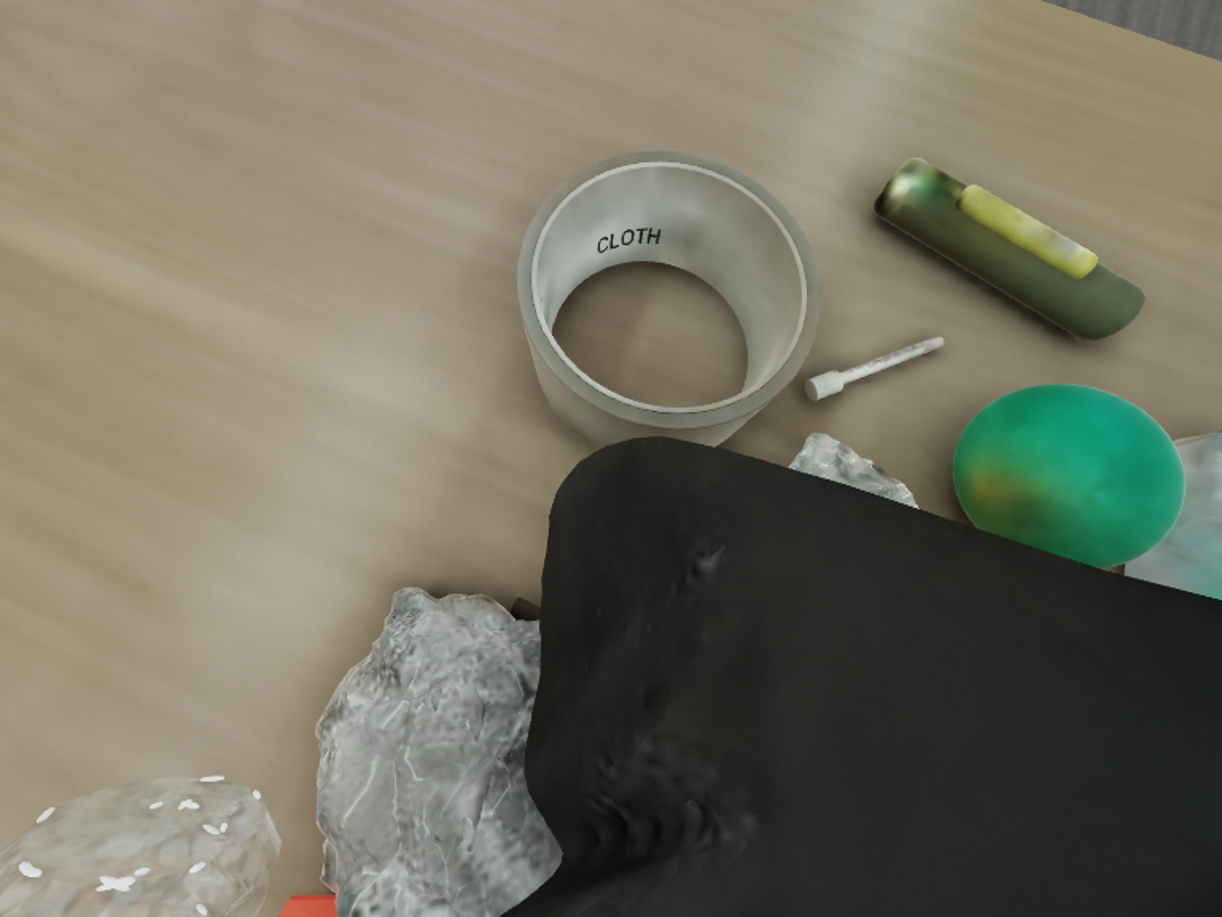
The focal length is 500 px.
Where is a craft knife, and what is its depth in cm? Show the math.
Pixel: (904, 199)
Edge pixels: (889, 176), (1131, 323)
Span in the image = sqrt((1131 - 889)**2 + (323 - 176)**2) = 283 px
True span ~ 9.8 cm
Depth = focal length * true span / span in the image = 500 * 9.8 / 283 = 17.3 cm
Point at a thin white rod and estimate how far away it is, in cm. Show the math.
Pixel: (834, 382)
Edge pixels: (806, 391), (943, 339)
Span in the image = sqrt((943 - 806)**2 + (391 - 339)**2) = 147 px
True span ~ 5.6 cm
Depth = focal length * true span / span in the image = 500 * 5.6 / 147 = 19.0 cm
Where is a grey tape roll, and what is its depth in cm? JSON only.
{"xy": [727, 242], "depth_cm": 16.8}
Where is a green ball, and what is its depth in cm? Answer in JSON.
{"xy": [1052, 487], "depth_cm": 14.1}
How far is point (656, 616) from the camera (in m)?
0.09
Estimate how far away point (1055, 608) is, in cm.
6.6
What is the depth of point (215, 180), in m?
0.20
